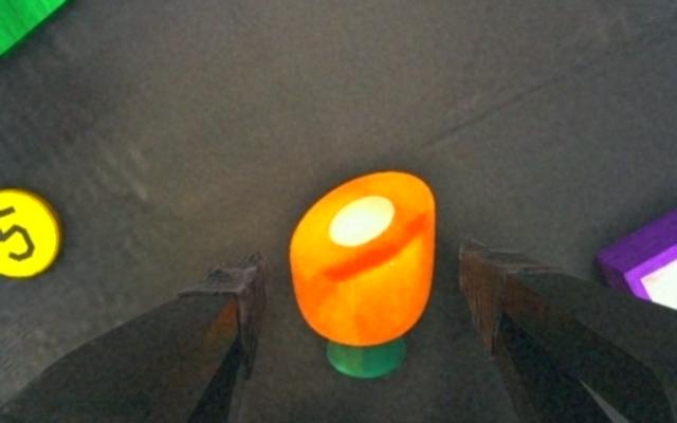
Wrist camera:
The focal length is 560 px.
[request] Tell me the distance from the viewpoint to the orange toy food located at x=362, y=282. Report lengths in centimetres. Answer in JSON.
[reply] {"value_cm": 12.4}
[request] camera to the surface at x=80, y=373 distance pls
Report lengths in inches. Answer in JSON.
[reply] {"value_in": 3.1}
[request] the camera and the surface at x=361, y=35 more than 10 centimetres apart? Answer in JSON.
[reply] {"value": true}
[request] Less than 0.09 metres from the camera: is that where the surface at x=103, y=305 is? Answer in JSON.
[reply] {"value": false}
